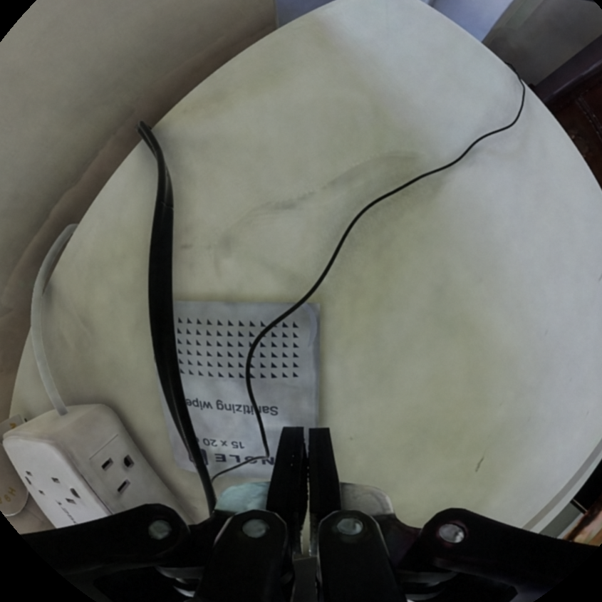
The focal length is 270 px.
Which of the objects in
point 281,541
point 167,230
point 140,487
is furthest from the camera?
point 140,487

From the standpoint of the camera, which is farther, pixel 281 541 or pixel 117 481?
pixel 117 481

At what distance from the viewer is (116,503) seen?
0.244 feet

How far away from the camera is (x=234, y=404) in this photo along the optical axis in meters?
0.097

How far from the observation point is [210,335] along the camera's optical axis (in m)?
0.095

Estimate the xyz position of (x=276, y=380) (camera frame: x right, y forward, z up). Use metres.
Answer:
(-0.009, 0.096, -0.029)

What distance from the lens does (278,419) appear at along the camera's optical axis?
9.8 cm

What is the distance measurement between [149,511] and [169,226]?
6.8cm

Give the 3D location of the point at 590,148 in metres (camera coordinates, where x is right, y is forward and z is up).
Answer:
(0.721, 0.305, 0.358)

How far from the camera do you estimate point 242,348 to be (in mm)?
96

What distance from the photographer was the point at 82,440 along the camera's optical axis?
0.256 feet

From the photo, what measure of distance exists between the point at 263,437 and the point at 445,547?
55mm

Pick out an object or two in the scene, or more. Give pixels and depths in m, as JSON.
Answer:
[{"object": "thin wire", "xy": [369, 205], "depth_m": 0.082}, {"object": "black power cord", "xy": [155, 278], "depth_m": 0.058}]

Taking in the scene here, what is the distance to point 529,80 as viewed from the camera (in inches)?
20.89

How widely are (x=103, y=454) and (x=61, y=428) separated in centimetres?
2.2

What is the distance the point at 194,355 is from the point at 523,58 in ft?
4.436

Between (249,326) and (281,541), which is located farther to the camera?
(249,326)

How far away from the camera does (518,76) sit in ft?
0.244
